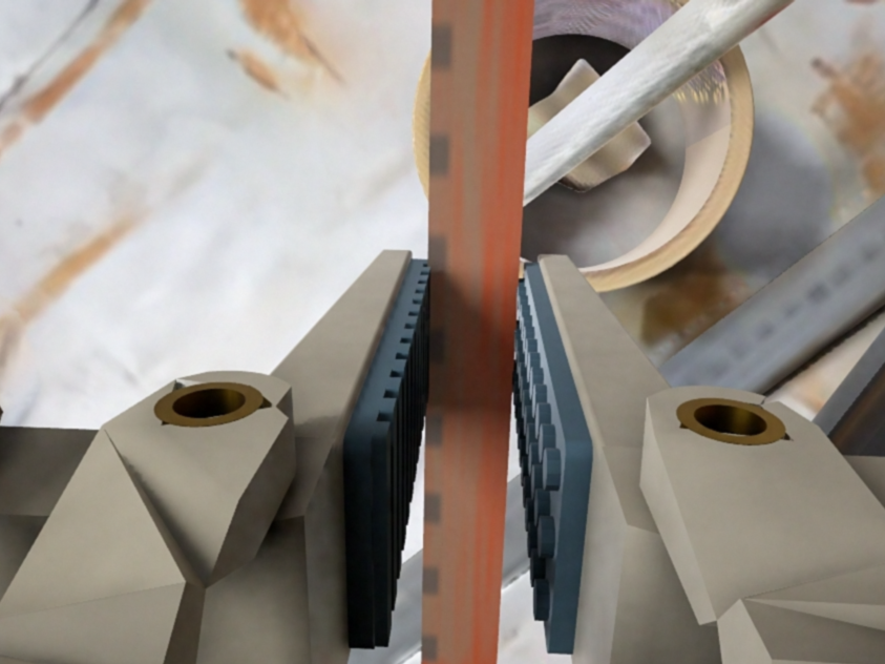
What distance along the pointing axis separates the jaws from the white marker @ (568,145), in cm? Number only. 11.0
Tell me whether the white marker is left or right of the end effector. right
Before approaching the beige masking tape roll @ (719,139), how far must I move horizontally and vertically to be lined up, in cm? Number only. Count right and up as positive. 6.5, 1.7
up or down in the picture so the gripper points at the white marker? up
